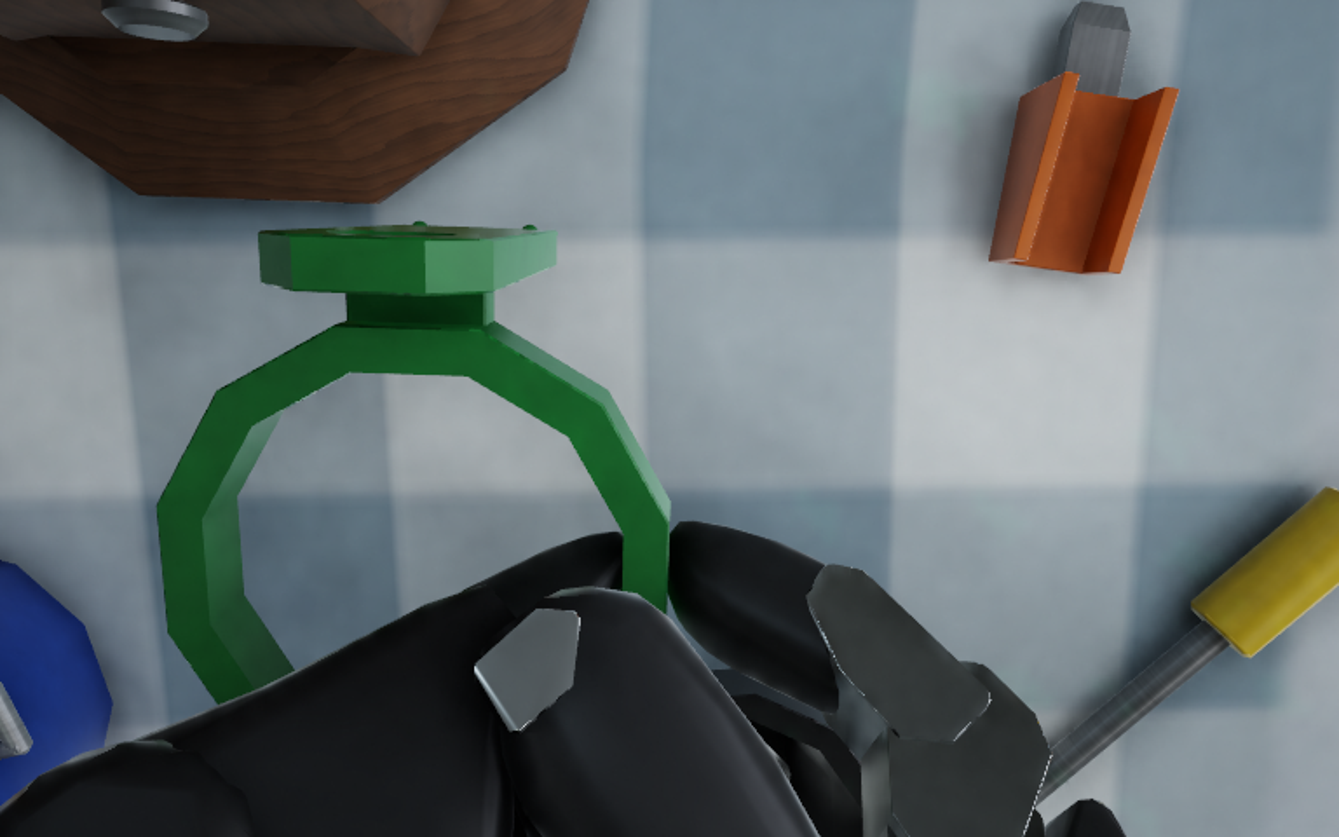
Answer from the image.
Input: I'm about to grab the orange open channel. How wide is it?
1) 52 millimeters
2) 16 millimeters
3) 96 millimeters
4) 29 millimeters
Output: 4) 29 millimeters
Input: I'm curious how long the orange open channel is.
1) 52 millimeters
2) 30 millimeters
3) 88 millimeters
4) 150 millimeters
Output: 1) 52 millimeters
Input: Quick one: the green ring holder or the orange open channel, which is farther out from the camera?
1) the green ring holder
2) the orange open channel
Output: 2) the orange open channel
